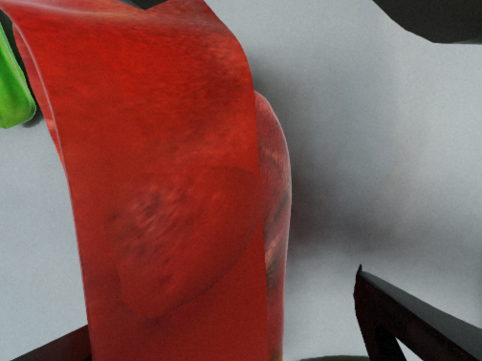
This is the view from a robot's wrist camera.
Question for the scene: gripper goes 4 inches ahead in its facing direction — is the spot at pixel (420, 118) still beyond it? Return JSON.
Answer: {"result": true}
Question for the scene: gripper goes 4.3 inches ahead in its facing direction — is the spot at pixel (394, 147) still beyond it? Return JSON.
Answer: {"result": true}
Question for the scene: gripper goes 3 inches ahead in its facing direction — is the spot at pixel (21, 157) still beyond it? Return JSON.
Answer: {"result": true}
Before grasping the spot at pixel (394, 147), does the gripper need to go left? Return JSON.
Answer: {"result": false}
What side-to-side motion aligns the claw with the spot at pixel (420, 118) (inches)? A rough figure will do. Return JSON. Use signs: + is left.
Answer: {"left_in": -5}
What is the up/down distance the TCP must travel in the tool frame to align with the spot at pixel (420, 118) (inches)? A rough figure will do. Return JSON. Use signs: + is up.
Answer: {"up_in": 2}
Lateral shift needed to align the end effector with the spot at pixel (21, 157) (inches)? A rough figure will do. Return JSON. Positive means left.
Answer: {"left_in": 8}
